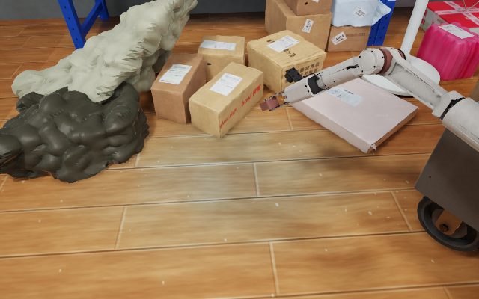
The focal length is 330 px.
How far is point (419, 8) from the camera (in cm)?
128.6
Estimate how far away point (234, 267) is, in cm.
85.7
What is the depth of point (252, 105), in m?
1.34
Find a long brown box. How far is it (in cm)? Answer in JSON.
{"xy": [213, 112], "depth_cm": 114.0}
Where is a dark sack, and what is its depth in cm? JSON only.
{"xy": [42, 138], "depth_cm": 102.2}
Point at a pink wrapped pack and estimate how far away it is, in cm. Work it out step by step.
Location: (444, 52)
Edges: (424, 35), (476, 67)
Span in pixels = √((476 - 424)² + (67 - 35)²) = 61 px
True span ≈ 25.9 cm
Distance from the camera = focal length × true span / span in pixels = 330 × 25.9 / 61 = 140.1 cm
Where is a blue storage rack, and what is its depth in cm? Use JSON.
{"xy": [79, 40], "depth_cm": 160.7}
